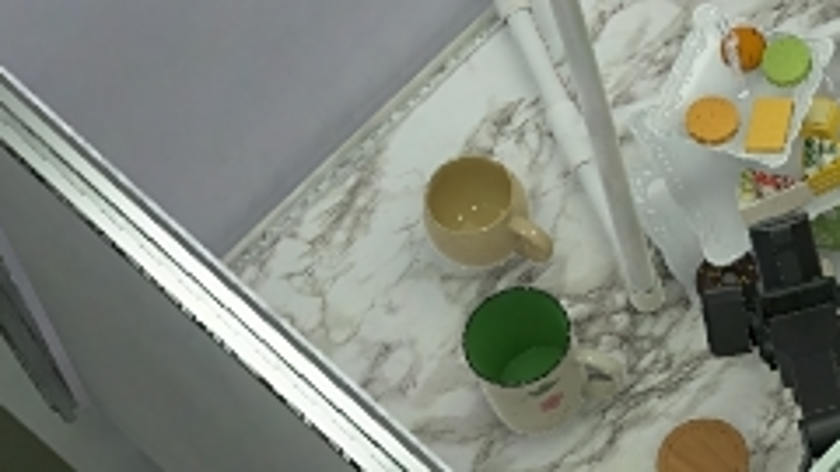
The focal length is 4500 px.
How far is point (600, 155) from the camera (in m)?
4.04
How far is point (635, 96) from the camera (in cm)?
444.7
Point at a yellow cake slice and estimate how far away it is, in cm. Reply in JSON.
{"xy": [820, 159], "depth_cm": 419.4}
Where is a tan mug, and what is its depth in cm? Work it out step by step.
Pixel: (460, 222)
Edge pixels: (478, 153), (491, 264)
Apparent span = √((491 − 478)² + (264 − 153)²) = 112 px
True span ≈ 10.8 cm
Depth = focal length × true span / apparent span = 4500 × 10.8 / 112 = 433.9 cm
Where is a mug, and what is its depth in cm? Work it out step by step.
Pixel: (526, 337)
Edge pixels: (476, 306), (578, 408)
Apparent span = √((578 − 476)² + (408 − 306)²) = 144 px
True span ≈ 14.3 cm
Depth = focal length × true span / apparent span = 4500 × 14.3 / 144 = 446.9 cm
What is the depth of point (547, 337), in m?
4.28
